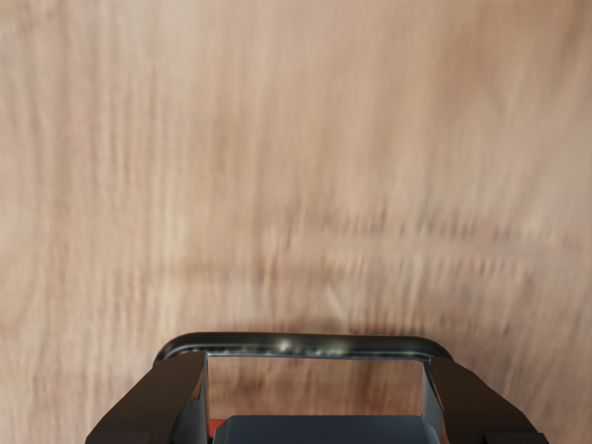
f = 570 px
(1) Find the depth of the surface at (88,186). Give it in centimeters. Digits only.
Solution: 20.9
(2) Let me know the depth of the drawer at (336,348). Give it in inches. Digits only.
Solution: 7.3
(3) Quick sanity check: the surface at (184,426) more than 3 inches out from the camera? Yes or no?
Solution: yes
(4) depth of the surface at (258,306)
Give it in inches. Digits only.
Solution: 8.9
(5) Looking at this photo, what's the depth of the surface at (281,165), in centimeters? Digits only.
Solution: 20.6
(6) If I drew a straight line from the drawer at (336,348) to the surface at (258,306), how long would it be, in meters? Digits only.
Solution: 0.049
